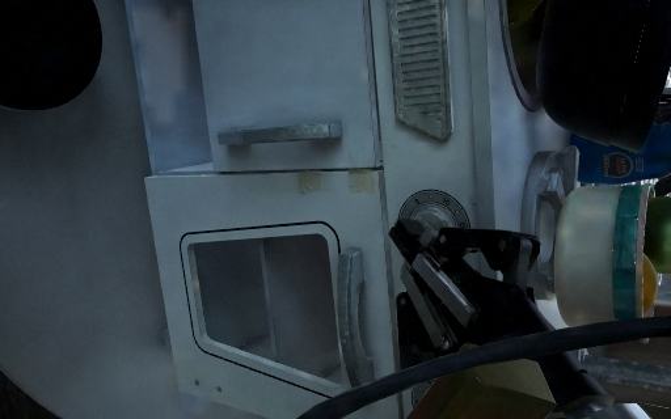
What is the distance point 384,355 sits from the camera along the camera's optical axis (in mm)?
464

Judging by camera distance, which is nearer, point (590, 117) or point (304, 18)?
point (590, 117)

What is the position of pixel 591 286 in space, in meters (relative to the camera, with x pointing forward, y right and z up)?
(0.396, 0.184, -0.055)

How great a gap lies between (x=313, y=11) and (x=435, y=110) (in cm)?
13.0

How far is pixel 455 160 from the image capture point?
39.6 cm

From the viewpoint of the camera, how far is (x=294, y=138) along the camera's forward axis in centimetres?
43.6

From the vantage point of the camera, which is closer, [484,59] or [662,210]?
[484,59]

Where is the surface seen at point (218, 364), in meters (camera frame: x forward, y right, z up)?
(0.590, -0.126, -0.166)

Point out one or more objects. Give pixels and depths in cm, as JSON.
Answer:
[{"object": "black bowl", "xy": [586, 59], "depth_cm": 37.2}]

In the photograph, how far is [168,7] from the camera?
1.997ft

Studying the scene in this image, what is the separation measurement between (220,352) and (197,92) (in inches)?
11.77

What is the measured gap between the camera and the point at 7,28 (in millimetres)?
538

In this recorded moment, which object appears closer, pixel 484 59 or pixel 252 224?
pixel 484 59

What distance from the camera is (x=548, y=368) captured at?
0.27 metres

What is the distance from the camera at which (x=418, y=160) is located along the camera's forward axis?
41.2cm

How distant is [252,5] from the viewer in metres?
0.47

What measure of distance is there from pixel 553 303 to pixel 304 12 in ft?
1.17

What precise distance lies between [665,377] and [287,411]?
1.308ft
